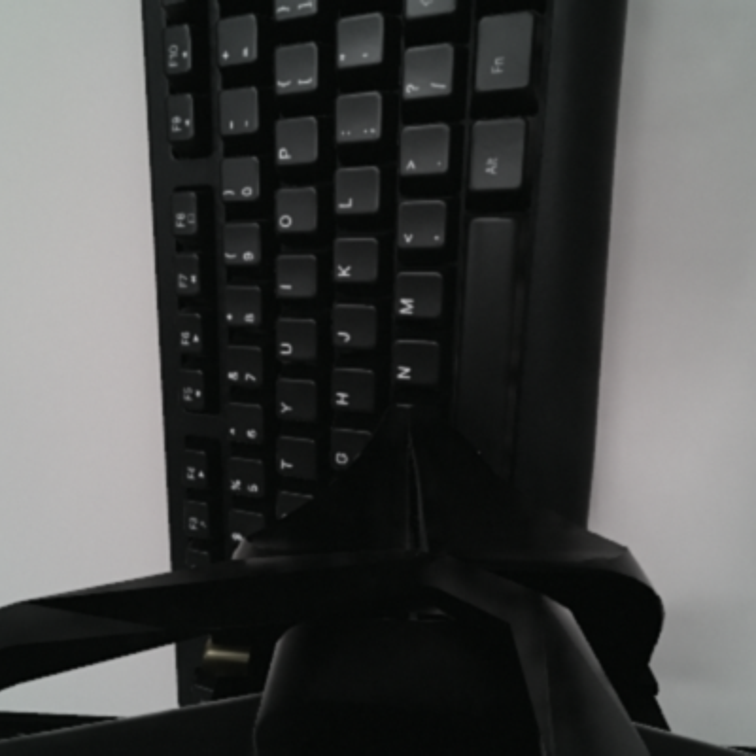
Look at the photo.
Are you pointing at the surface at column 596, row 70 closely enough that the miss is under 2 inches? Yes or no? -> no
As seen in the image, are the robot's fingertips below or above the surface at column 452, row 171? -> below
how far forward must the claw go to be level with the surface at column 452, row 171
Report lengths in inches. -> 1.1 inches
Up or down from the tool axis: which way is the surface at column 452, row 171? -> up
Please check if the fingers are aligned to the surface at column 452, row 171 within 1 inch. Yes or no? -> no
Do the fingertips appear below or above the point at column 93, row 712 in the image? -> above
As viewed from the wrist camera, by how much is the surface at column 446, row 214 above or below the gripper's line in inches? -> up: 2.3 inches
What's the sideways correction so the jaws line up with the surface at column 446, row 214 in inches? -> right: 0.4 inches
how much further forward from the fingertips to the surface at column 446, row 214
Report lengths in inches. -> 0.9 inches
